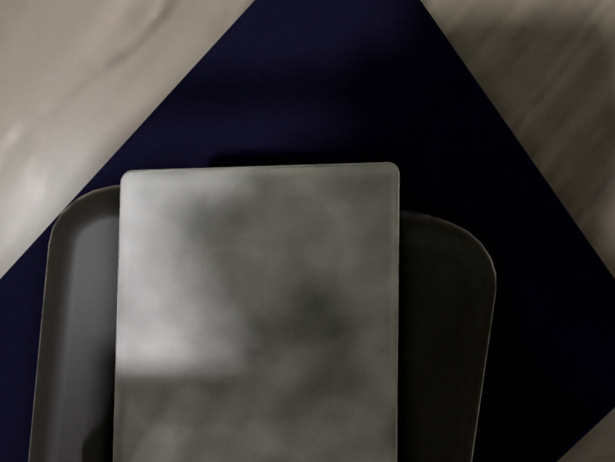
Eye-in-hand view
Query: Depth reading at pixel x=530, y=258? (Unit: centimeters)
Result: 13.8
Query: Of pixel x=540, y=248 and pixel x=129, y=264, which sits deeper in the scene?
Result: pixel x=540, y=248
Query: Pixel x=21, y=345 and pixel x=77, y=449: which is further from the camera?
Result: pixel x=21, y=345
